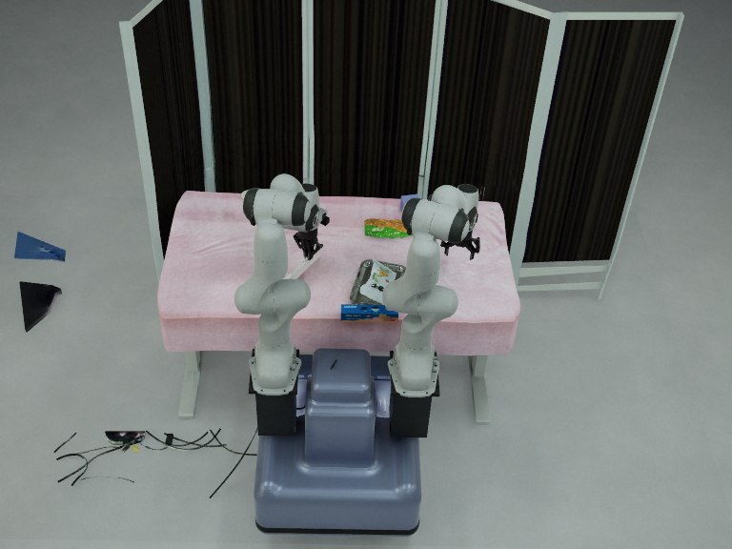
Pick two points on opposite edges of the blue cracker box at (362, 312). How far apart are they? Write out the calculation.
True size ≈ 21.7 cm
Edges: (340, 312), (398, 314)
Size in pixels = √((398 - 340)² + (314 - 312)²) = 58 px
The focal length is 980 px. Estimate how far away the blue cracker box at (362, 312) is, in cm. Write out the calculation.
Depth = focal length × true size / size in pixels = 980 × 21.7 / 58 = 366.7 cm
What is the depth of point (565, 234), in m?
4.567
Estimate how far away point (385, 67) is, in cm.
420.9
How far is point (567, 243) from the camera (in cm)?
460.4
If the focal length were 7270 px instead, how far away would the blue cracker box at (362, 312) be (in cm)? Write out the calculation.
Depth = focal length × true size / size in pixels = 7270 × 21.7 / 58 = 2720.0 cm
